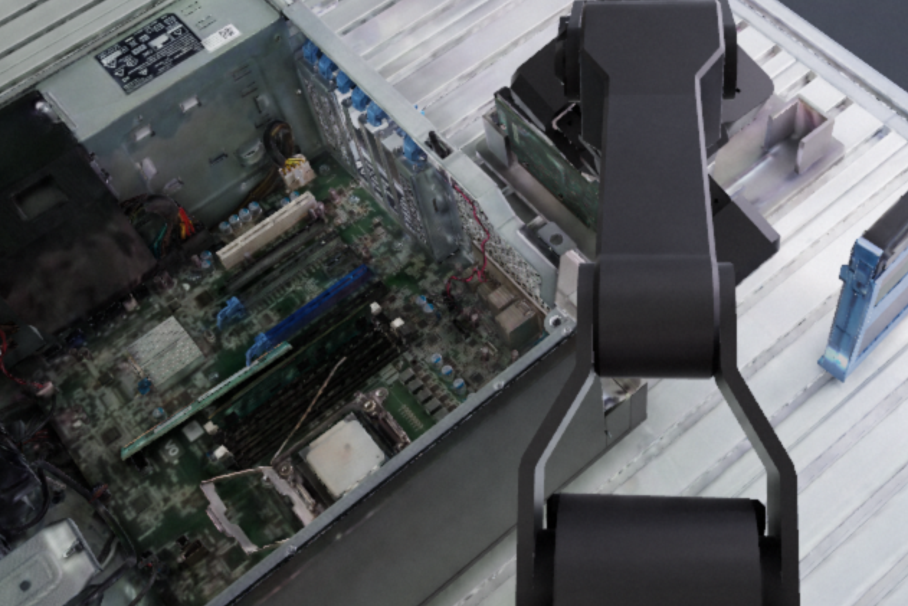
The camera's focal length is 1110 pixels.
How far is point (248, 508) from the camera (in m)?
0.735
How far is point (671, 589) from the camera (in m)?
0.314
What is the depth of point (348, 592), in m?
0.615
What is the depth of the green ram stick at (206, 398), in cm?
73.1
